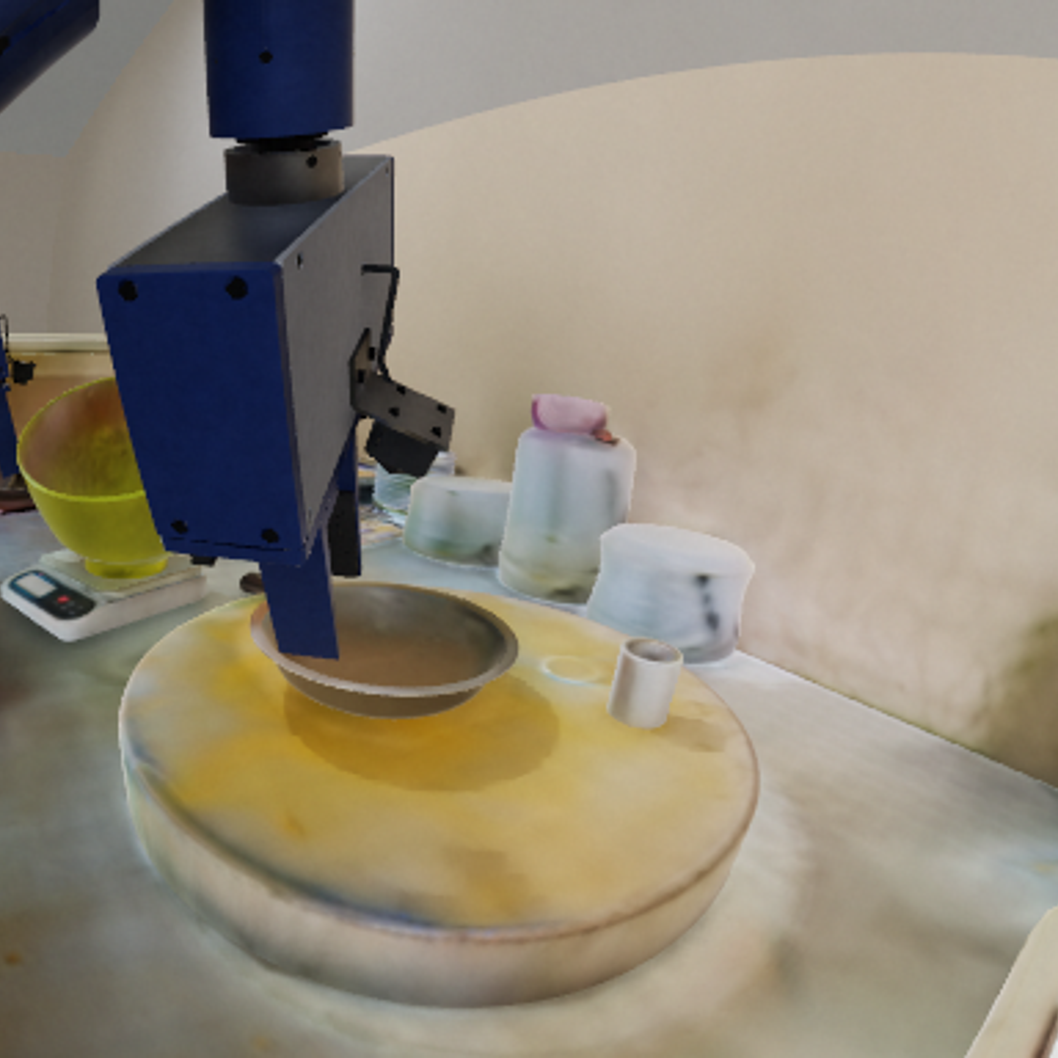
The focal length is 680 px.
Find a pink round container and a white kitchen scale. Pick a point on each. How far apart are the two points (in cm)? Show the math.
Pink round container: pixel (590, 422), depth ~ 77.3 cm
White kitchen scale: pixel (50, 590), depth ~ 57.9 cm
Offset across the image ~ 57.8 cm
Depth offset = 77.3 - 57.9 = 19.4 cm
Straight-line distance = sqrt(offset across the image**2 + depth offset**2) = sqrt(57.8**2 + 19.4**2) = 61.0 cm
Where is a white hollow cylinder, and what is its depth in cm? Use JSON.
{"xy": [637, 670], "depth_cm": 41.1}
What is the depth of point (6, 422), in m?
0.594
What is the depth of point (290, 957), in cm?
25.7
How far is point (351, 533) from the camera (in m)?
0.305
